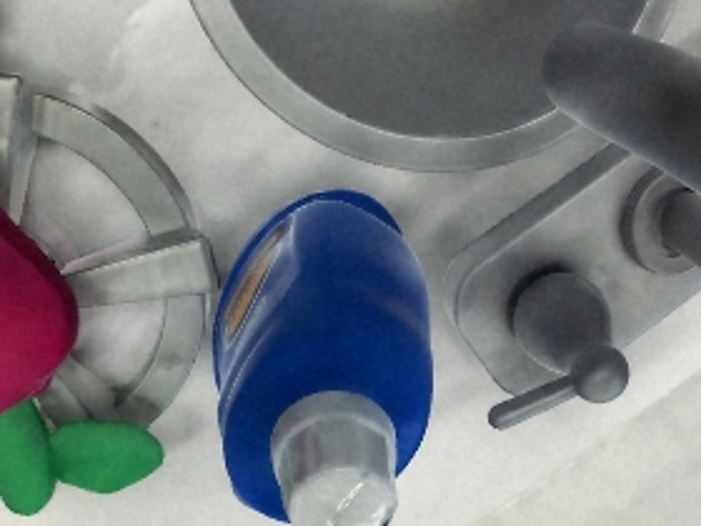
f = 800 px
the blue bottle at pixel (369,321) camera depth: 16.4 centimeters
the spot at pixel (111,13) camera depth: 22.3 centimeters
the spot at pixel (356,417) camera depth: 14.8 centimeters
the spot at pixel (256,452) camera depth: 16.2 centimeters
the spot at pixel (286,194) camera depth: 24.6 centimeters
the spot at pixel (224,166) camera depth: 24.2 centimeters
